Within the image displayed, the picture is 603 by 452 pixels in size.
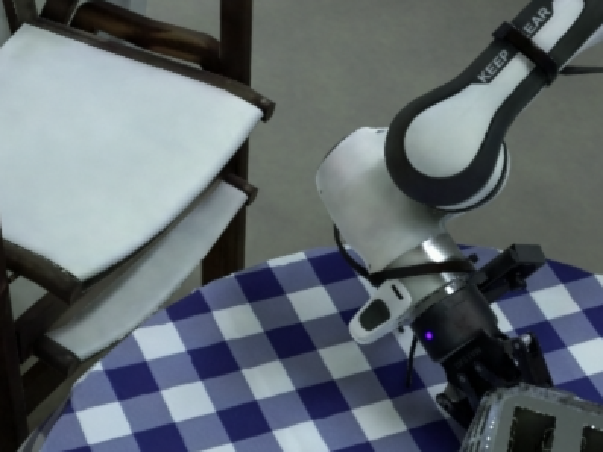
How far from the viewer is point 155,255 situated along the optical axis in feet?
6.552

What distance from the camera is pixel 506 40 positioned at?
1286 millimetres

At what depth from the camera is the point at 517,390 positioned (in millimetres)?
1211

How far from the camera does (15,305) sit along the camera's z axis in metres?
1.865

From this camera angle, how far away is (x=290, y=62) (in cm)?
305.4

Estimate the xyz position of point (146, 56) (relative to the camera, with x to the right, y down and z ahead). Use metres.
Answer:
(-0.219, -0.239, 2.028)

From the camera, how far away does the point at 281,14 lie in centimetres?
317.6

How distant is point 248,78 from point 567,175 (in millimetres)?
1106

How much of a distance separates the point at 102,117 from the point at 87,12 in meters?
0.206

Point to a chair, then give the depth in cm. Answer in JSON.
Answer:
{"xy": [84, 123], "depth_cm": 195.7}

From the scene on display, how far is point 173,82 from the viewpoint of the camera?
198.8 centimetres

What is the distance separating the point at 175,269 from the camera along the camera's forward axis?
1986mm

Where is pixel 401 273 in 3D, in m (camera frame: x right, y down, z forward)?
(0.094, 0.045, 1.349)
